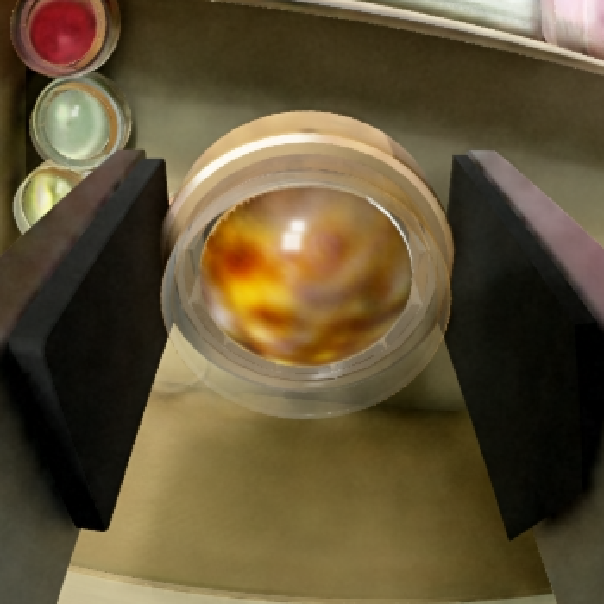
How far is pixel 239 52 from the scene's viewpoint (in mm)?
197

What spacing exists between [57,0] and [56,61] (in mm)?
23

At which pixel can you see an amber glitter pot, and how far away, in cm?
[328, 311], 6.7 cm

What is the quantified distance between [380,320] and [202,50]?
16.4cm

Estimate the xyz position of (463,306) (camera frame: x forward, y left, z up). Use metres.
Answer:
(0.067, -0.019, -0.001)

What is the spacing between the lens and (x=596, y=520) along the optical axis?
0.123 ft

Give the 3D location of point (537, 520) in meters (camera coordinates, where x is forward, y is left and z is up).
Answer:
(0.045, -0.020, -0.020)

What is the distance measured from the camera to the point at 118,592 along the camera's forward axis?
0.679ft

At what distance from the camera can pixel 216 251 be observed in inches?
2.68

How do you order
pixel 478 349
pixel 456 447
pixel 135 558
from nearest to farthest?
pixel 478 349 → pixel 135 558 → pixel 456 447

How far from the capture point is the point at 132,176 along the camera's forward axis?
0.06 m

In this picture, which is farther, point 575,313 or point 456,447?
point 456,447

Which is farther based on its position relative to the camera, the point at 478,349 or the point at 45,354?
the point at 478,349

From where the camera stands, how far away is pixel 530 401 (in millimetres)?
46

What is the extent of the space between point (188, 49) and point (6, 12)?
71mm

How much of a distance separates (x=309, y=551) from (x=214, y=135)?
0.544 ft

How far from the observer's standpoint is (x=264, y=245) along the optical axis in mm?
65

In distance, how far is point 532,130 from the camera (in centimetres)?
21.3
